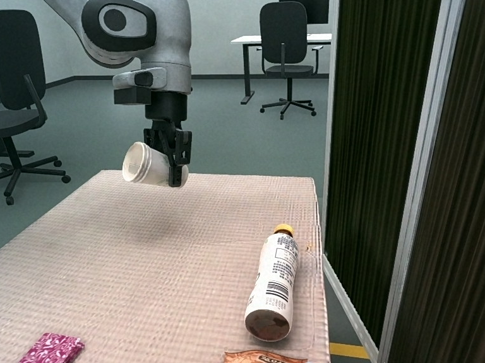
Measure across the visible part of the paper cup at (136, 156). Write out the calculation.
True size: about 7.2 cm
Endpoints: (128, 181), (141, 142)
Apparent size = sqrt((141 - 128)^2 + (181 - 142)^2) = 41 px
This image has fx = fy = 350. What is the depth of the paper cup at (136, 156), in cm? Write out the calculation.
Depth = focal length * true size / apparent size = 350 * 7.2 / 41 = 61.5 cm
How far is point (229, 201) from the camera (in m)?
0.805
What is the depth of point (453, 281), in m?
0.631
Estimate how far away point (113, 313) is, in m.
0.518
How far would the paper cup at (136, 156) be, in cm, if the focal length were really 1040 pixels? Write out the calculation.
Depth = focal length * true size / apparent size = 1040 * 7.2 / 41 = 182.6 cm
